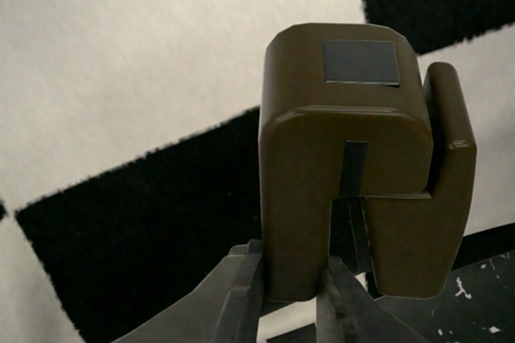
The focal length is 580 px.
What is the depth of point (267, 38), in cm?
19.2
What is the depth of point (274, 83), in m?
0.101
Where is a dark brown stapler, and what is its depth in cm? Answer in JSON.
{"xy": [324, 84], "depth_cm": 9.7}
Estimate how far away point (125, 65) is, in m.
0.189
